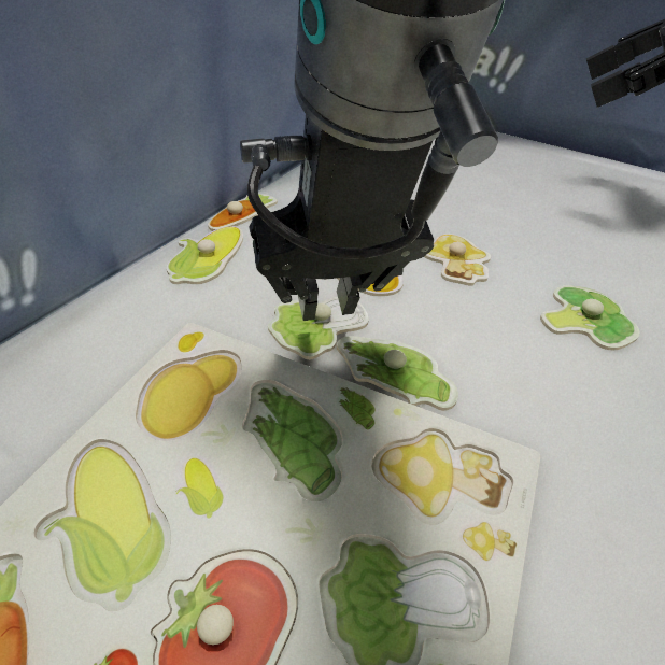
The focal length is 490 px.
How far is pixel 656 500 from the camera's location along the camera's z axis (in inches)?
9.72

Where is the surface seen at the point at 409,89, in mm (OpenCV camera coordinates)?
(21, -67, 140)

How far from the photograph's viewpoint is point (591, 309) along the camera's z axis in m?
0.343

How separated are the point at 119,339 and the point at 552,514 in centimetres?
26.5

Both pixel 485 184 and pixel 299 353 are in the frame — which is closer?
pixel 299 353

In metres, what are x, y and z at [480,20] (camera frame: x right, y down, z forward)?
(0.038, -0.080, 0.130)

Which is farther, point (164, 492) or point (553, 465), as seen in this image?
point (553, 465)

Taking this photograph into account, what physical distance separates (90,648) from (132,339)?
0.178 metres

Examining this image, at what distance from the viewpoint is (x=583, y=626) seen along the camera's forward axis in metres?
0.201

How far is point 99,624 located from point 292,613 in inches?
2.96

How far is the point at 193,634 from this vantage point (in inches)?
7.25

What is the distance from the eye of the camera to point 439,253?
0.396m

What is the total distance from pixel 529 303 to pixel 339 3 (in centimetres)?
27.8

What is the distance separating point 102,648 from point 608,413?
277mm

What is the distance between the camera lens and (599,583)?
0.705 feet

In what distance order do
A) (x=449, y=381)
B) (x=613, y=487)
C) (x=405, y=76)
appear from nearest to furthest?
(x=405, y=76) → (x=613, y=487) → (x=449, y=381)

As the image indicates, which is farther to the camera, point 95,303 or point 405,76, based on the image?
point 95,303

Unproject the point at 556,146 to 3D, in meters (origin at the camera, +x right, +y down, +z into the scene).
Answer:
(0.254, -0.210, 0.576)

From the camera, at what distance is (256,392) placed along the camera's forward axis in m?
0.279

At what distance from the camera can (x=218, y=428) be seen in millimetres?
256

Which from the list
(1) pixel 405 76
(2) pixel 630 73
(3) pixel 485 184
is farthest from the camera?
(3) pixel 485 184

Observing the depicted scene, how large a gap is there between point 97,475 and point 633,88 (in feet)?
1.476

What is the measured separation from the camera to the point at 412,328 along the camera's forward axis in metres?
0.332
